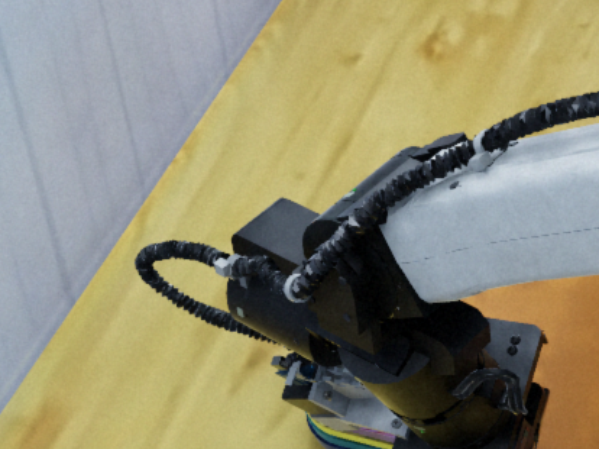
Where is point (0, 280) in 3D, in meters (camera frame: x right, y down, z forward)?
(-0.189, 0.035, 1.098)

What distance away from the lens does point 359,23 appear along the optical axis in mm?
1399

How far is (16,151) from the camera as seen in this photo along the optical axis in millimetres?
1089

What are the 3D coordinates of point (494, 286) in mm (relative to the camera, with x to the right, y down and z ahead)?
(84, 26, 736)

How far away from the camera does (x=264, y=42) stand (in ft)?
4.556

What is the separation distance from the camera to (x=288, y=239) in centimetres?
86.0

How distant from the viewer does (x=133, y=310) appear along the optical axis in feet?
3.850

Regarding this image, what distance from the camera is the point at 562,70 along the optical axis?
1.338 metres

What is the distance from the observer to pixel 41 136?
111.4 cm

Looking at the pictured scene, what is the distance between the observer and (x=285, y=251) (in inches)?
33.61

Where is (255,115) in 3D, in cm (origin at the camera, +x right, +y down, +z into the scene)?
(-3.3, -8.3, 132.1)

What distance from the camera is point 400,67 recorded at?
1.354 metres
